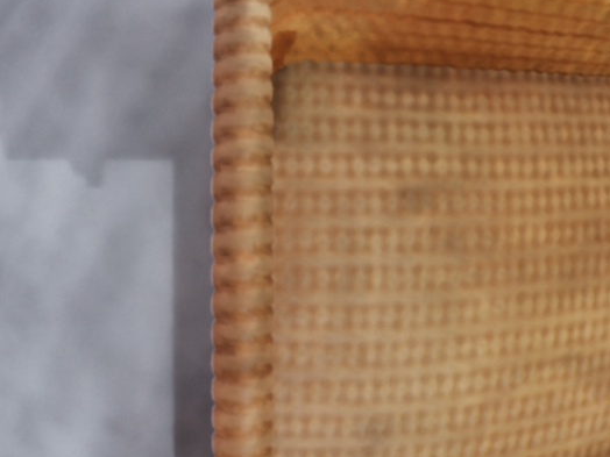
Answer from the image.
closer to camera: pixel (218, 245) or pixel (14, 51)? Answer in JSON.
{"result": "pixel (218, 245)"}

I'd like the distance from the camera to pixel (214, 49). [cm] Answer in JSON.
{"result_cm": 12.1}

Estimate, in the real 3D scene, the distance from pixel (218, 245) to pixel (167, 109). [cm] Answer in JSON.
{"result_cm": 13.9}

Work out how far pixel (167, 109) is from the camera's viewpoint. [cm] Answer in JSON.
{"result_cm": 23.6}

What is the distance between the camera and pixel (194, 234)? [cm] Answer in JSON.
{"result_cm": 23.7}

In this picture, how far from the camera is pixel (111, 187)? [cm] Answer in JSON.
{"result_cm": 23.2}

